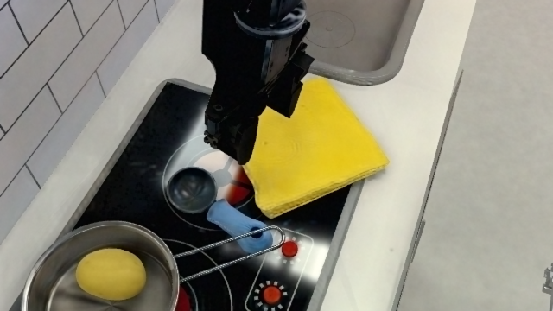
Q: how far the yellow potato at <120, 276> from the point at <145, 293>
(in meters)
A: 0.032
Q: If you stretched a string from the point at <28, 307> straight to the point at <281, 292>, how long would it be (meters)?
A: 0.164
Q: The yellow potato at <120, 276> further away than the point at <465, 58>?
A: no
